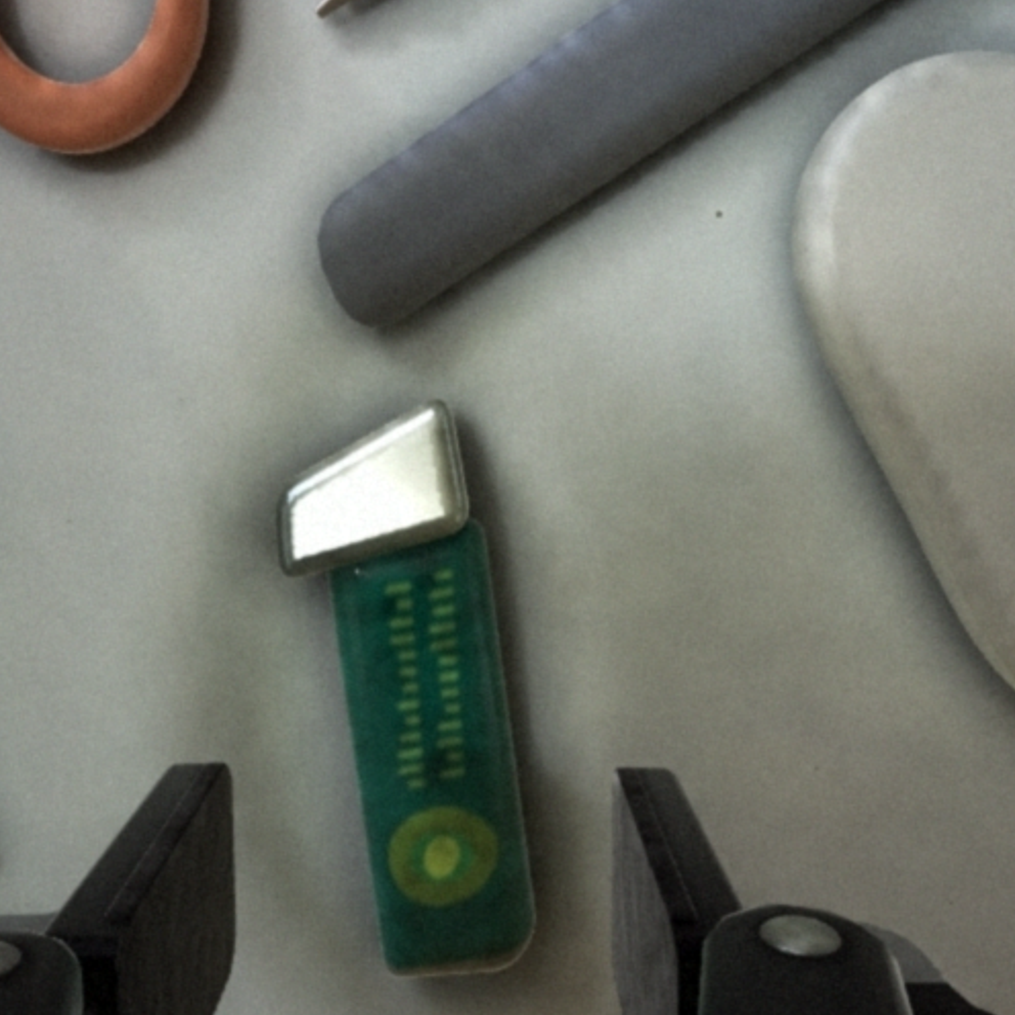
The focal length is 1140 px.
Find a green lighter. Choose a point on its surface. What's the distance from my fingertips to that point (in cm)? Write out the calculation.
Where the fingertips would meet: pixel (426, 858), depth ≈ 11.8 cm
Green lighter: pixel (418, 690), depth ≈ 16.7 cm
Forward = object depth - fingertip depth = 16.7 - 11.8 = 4.9 cm
Right of the fingertips ≈ -0.3 cm
Down from the fingertips ≈ -0.8 cm
Straight-line distance = sqrt(forward^2 + right^2 + down^2) = sqrt(4.9^2 + (-0.3)^2 + (-0.8)^2) = 5.0 cm
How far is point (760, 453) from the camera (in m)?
0.176
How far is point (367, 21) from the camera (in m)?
0.170
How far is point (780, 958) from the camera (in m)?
0.068
